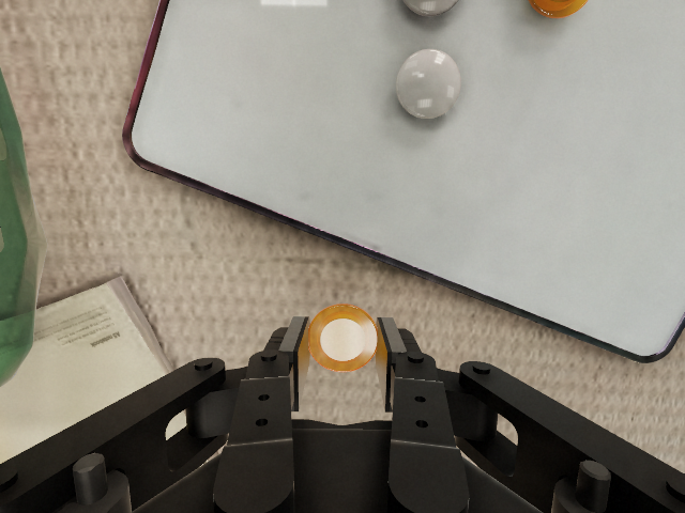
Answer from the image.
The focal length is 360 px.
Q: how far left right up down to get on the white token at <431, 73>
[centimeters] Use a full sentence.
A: The horizontal and vertical correction to target the white token at <431, 73> is 3.9 cm right and 11.4 cm up.
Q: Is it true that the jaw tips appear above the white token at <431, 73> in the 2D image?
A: No.
